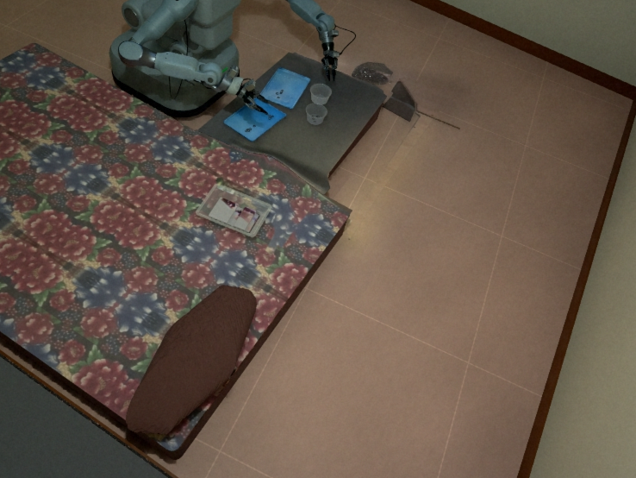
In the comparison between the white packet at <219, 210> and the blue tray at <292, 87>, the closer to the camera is the white packet.
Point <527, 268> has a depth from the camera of 2.64m.
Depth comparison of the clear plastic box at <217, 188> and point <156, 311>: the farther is the clear plastic box at <217, 188>.
